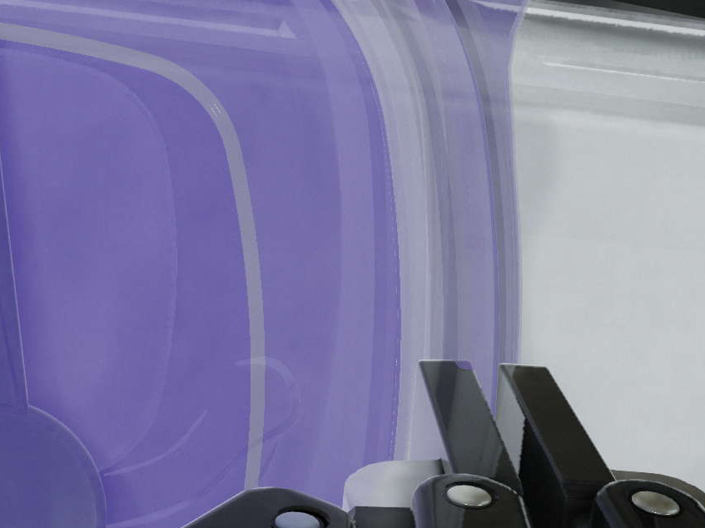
In this picture, how far from the camera is the spot at pixel column 439, row 460? Don't use digits.
Answer: One hundred forty-five millimetres.
Tell which is farther away: the spot at pixel column 680, row 514 or the spot at pixel column 579, row 241.
Answer: The spot at pixel column 579, row 241.
Range to the spot at pixel column 426, row 421? Don't use digits.
Answer: One hundred fifty-seven millimetres.
Need depth of the spot at pixel column 349, row 500 from the camera. Don't use digits.
Answer: One hundred thirty-five millimetres.
From the camera's point of view, which is nearer: the spot at pixel column 622, row 474 or the spot at pixel column 677, row 386?
Answer: The spot at pixel column 622, row 474.
How far do you reckon the spot at pixel column 349, row 500 is from the spot at pixel column 680, row 514? Don't use digits.
Answer: Thirty-four millimetres.
how far is it the spot at pixel column 439, row 460 to the spot at pixel column 677, row 386
Don't use digits.
Answer: One hundred eighteen millimetres.
